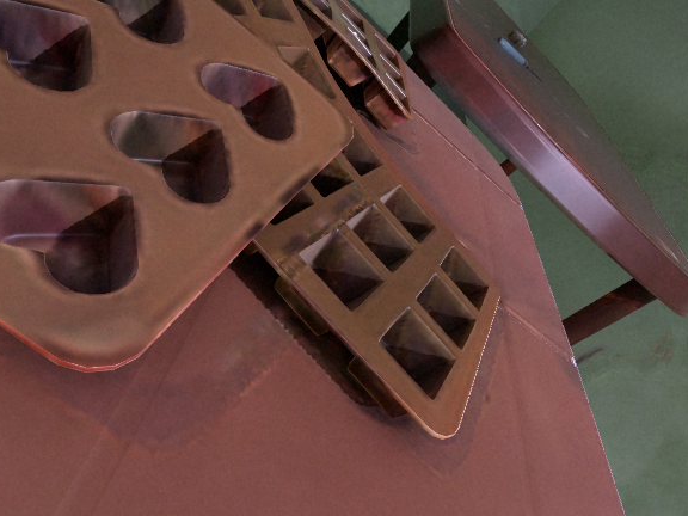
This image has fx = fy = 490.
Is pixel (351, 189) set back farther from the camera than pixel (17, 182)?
yes
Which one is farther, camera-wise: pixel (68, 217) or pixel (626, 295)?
pixel (626, 295)
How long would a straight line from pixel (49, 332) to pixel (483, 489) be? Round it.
14 centimetres
